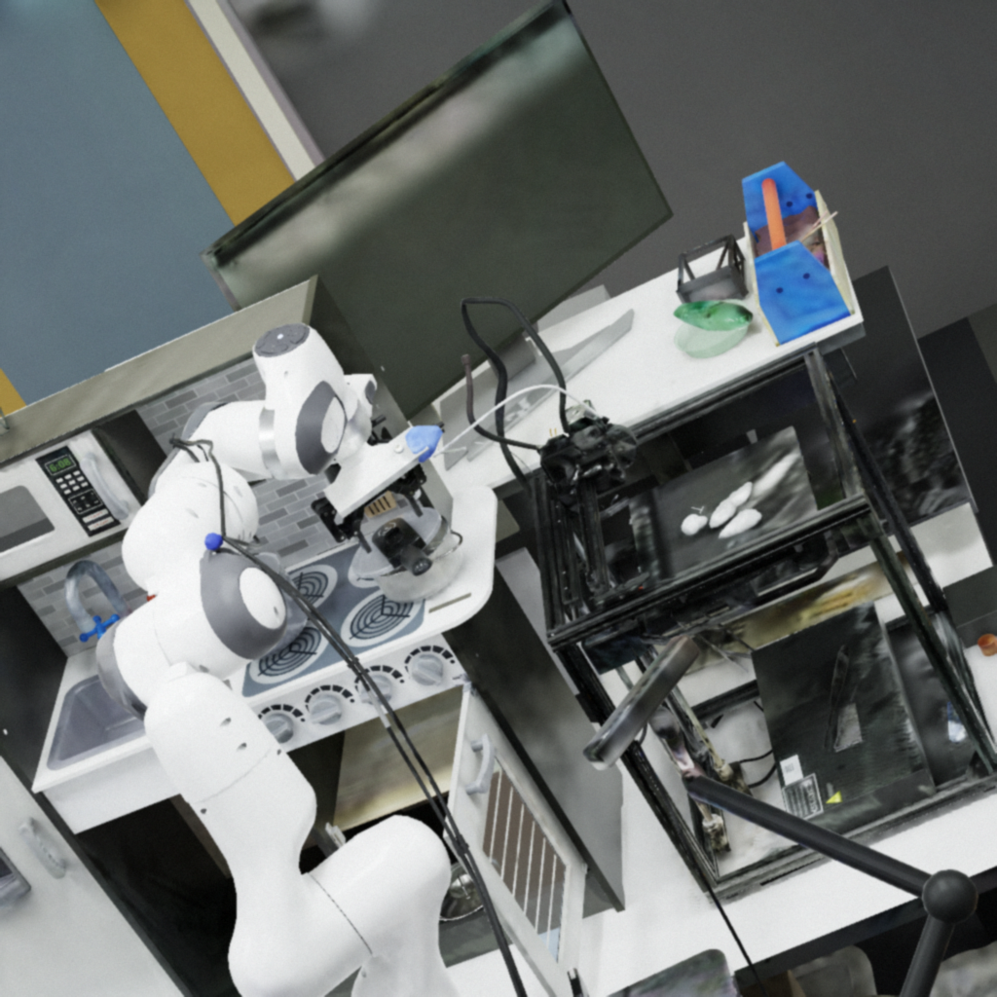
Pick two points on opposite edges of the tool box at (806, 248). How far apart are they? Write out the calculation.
Actual span ≈ 13.2 cm
Edge pixels: (748, 259), (840, 243)
Apparent span = √((840 − 748)² + (259 − 243)²) = 93 px
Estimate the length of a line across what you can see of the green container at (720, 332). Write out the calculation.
Actual span ≈ 7.5 cm
Edge pixels: (711, 300), (714, 356)
Apparent span = √((714 − 711)² + (356 − 300)²) = 56 px
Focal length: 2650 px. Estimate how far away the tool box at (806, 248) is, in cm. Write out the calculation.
Depth = focal length × actual span / apparent span = 2650 × 13.2 / 93 = 376.1 cm
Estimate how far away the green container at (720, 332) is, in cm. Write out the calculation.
Depth = focal length × actual span / apparent span = 2650 × 7.5 / 56 = 354.9 cm
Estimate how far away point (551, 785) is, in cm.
340.7
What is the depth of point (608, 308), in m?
3.796
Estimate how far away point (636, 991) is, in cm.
305.0
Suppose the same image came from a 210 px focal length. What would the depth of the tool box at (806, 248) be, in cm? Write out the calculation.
Depth = focal length × actual span / apparent span = 210 × 13.2 / 93 = 29.8 cm
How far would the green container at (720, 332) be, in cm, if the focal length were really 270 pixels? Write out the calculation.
Depth = focal length × actual span / apparent span = 270 × 7.5 / 56 = 36.2 cm
